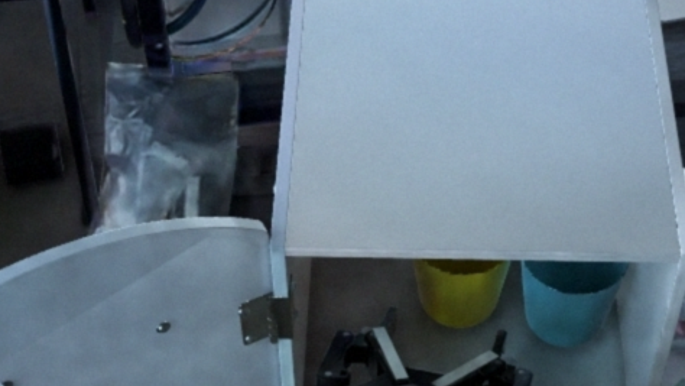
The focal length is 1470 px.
**Is the camera more than 170 centimeters away from the black box located at (57, 161)? Answer yes or no.**
Yes.

**Is point (171, 143) further away from the camera than point (22, 308)? Answer yes or no.**
Yes.

**I want to know how far point (72, 324) is from the camera. [centimetres]**
86

**How far do you reckon point (72, 324) is from the black box located at (57, 161)? [centimetres]**
215

